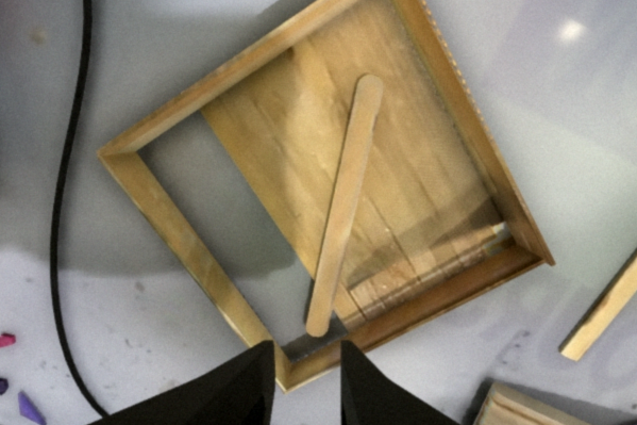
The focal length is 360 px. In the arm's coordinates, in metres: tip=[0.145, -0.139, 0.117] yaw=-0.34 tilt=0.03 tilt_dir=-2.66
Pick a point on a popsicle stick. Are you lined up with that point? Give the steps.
Popsicle stick: at (616, 301)
Spot straight below the gripper: (319, 288)
Offset right in the image ≈ 0.117 m
Offset up in the image ≈ -0.005 m
Image right, in the arm's axes = (cos(yaw), sin(yaw)) = (cos(-0.34), sin(-0.34)) = (0.943, -0.333)
Image up, in the arm's axes = (-sin(yaw), cos(yaw)) = (0.333, 0.943)
Move = offset right × image right + offset up × image up = 0.117 × (0.943, -0.333) + (-0.005) × (0.333, 0.943) = (0.109, -0.044) m
New position = tip + move = (0.145, -0.139) + (0.109, -0.044) = (0.254, -0.183) m
Length of the move = √(0.109² + (-0.044)²) = 0.118 m
Lined up (within 0.02 m)? 0.118 ≥ 0.02, so no
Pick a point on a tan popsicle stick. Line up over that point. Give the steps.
Tan popsicle stick: at (327, 288)
Spot straight below the gripper: (319, 288)
Offset right in the image ≈ 0.003 m
Offset up in the image ≈ 0.000 m
Image right, in the arm's axes = (cos(yaw), sin(yaw)) = (cos(-0.34), sin(-0.34)) = (0.943, -0.333)
Image up, in the arm's axes = (-sin(yaw), cos(yaw)) = (0.333, 0.943)
Move = offset right × image right + offset up × image up = 0.003 × (0.943, -0.333) + 0.000 × (0.333, 0.943) = (0.003, -0.001) m
New position = tip + move = (0.145, -0.139) + (0.003, -0.001) = (0.148, -0.140) m
Length of the move = √(0.003² + (-0.001)²) = 0.003 m
Lined up before the move (within 0.02 m)? 0.003 < 0.02, so yes
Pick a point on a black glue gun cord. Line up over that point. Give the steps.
Black glue gun cord: at (67, 354)
Spot straight below the gripper: (319, 288)
Offset right in the image ≈ -0.110 m
Offset up in the image ≈ -0.034 m
Image right, in the arm's axes = (cos(yaw), sin(yaw)) = (cos(-0.34), sin(-0.34)) = (0.943, -0.333)
Image up, in the arm's axes = (-sin(yaw), cos(yaw)) = (0.333, 0.943)
Move = offset right × image right + offset up × image up = -0.110 × (0.943, -0.333) + (-0.034) × (0.333, 0.943) = (-0.115, 0.005) m
New position = tip + move = (0.145, -0.139) + (-0.115, 0.005) = (0.030, -0.134) m
Length of the move = √((-0.115)² + 0.005²) = 0.115 m
Lined up before the move (within 0.02 m)? 0.115 ≥ 0.02, so no
